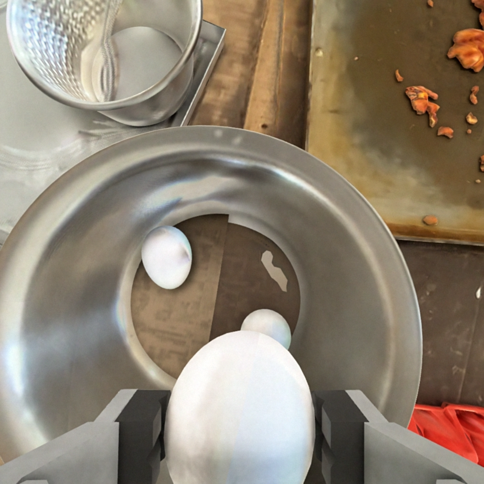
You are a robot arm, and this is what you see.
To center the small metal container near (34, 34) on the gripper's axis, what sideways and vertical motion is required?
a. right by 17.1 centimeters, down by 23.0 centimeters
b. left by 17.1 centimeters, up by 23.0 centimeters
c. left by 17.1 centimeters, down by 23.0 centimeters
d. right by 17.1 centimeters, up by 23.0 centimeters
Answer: b
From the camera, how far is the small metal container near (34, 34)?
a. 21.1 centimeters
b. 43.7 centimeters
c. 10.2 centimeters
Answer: a
